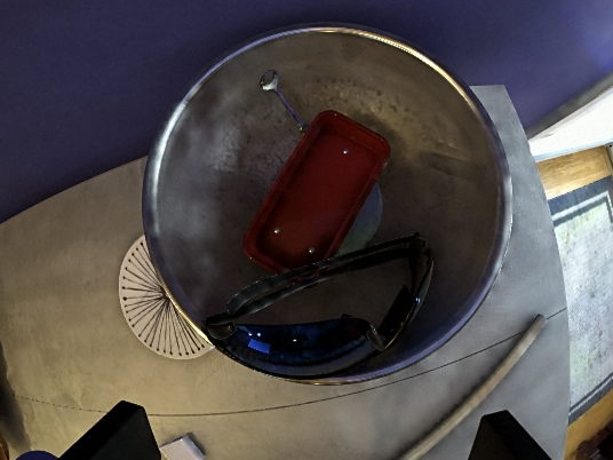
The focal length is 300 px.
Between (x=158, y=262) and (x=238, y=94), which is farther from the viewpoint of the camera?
(x=238, y=94)

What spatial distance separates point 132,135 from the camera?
23.5cm

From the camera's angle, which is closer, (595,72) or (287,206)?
(287,206)

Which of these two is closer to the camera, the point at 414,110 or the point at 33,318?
the point at 414,110

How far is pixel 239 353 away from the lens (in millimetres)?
113

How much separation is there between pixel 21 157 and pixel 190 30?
8.28 inches

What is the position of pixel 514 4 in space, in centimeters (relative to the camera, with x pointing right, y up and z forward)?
(16.4, 18.3, 14.5)

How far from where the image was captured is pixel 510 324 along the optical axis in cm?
19.3

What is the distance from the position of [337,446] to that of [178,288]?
6.97 inches

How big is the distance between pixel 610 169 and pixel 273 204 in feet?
5.761

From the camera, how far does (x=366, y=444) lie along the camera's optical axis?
0.190 metres

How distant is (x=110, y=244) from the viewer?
0.220 m

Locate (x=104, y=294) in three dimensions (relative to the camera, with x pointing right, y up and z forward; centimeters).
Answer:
(-18.0, -5.8, 21.6)

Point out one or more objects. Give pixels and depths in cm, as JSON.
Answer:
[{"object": "white adapter", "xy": [183, 450], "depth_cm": 18.9}]

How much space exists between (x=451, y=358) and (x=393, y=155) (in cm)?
16.2

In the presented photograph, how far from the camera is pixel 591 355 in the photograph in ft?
2.697

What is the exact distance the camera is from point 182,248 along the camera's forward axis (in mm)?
158

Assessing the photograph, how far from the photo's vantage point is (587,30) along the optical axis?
0.520 ft
